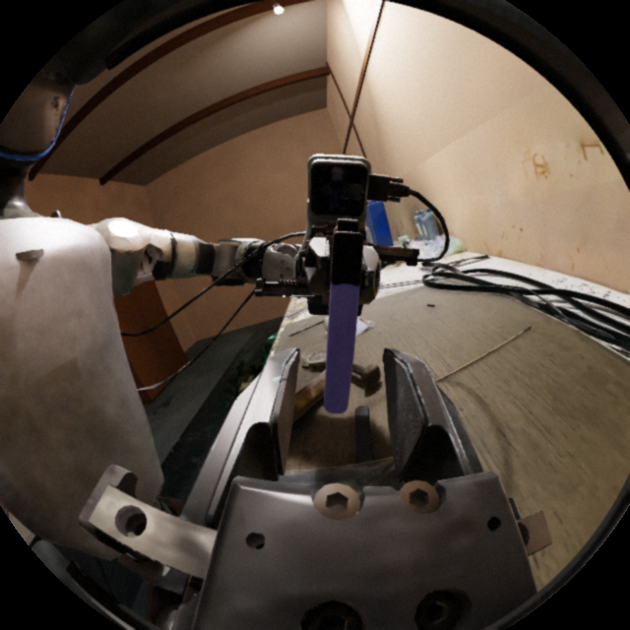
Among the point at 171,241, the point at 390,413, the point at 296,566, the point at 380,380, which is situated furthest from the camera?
the point at 380,380

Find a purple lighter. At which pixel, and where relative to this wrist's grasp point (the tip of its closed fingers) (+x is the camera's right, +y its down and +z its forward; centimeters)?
(343, 313), offset (0.0, -1.6, -1.1)

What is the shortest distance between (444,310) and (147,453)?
52.0cm

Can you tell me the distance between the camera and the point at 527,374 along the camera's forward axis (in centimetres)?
21.6

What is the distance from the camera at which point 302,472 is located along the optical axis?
0.170 m

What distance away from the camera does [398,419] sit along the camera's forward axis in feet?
0.238

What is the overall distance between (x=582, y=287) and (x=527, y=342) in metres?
0.333

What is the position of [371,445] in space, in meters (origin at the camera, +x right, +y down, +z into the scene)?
(0.054, 0.125, 0.218)

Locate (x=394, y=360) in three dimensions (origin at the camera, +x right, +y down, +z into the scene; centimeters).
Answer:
(2.8, 1.6, 8.5)

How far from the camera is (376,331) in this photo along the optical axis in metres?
0.469

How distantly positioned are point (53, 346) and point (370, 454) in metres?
0.270

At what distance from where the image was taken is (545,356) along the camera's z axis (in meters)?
0.223

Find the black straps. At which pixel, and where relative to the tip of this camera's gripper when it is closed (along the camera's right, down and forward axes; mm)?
(517, 291), offset (393, -61, 288)

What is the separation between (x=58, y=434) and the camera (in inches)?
3.64

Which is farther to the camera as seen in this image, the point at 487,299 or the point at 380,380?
the point at 487,299

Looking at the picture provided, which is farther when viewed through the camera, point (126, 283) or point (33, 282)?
point (126, 283)

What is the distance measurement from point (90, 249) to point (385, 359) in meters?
0.231

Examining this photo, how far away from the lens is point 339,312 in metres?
0.094

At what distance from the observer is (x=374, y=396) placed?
0.294 meters
